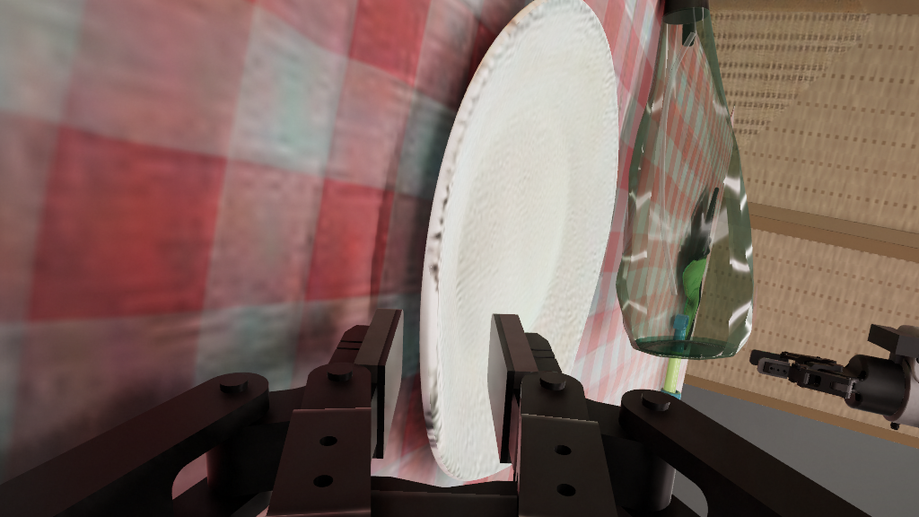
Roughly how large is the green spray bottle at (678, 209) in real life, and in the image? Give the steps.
Physical size ≈ 23.2 cm
Edge pixels: (659, 29), (694, 359)
Size in the image = √((694 − 659)² + (359 − 29)²) = 332 px
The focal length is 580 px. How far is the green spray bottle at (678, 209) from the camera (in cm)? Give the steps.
Distance = focal length × physical size ÷ size in the image = 580 × 23.2 ÷ 332 = 40.5 cm
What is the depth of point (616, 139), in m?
0.319
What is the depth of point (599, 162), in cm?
31.7
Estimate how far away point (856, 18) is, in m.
1.173
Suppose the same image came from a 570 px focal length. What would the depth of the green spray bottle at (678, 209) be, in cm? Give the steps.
Distance = focal length × physical size ÷ size in the image = 570 × 23.2 ÷ 332 = 39.8 cm
